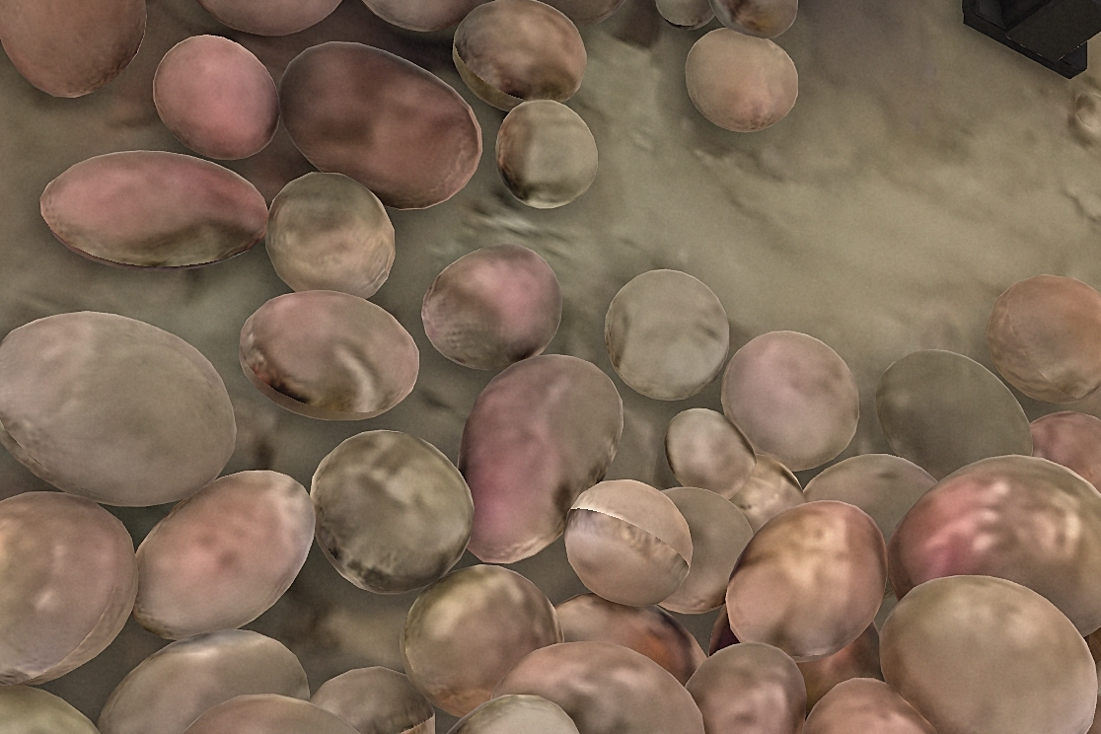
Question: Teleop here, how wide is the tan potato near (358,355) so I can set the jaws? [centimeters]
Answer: 4.8

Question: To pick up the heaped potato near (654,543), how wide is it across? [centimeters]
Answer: 3.2

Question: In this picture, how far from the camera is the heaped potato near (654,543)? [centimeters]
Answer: 39.0

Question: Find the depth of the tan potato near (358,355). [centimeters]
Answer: 39.0

